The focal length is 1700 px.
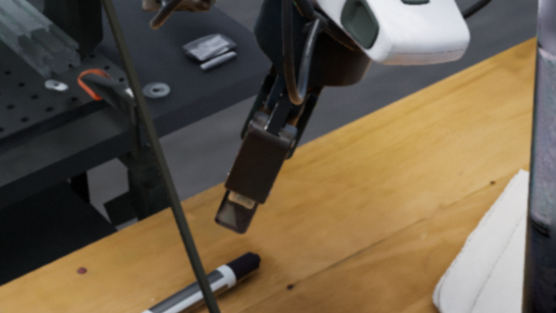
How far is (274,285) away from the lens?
51.93 inches

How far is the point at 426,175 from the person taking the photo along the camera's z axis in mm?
1427

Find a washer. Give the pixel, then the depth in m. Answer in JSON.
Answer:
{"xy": [151, 94], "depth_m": 1.567}

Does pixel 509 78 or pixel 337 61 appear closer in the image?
pixel 337 61

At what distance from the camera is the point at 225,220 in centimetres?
107.6

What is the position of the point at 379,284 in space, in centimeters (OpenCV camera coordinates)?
(7.9, 9.9, 131.7)

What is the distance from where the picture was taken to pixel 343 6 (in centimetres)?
95.5

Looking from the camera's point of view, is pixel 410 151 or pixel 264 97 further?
pixel 410 151

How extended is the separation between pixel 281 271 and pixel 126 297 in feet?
0.40

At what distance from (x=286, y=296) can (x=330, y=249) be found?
66 millimetres

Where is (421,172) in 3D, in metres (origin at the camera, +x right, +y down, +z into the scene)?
(0.121, 0.013, 1.431)

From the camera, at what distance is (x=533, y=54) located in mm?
1571

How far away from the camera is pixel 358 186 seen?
141.7 centimetres

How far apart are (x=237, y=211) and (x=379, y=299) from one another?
0.27 m

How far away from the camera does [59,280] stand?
1.33m

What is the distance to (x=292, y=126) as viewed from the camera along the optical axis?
3.384ft

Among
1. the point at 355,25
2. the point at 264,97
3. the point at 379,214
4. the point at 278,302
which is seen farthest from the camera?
the point at 379,214

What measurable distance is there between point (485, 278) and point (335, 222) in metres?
0.14
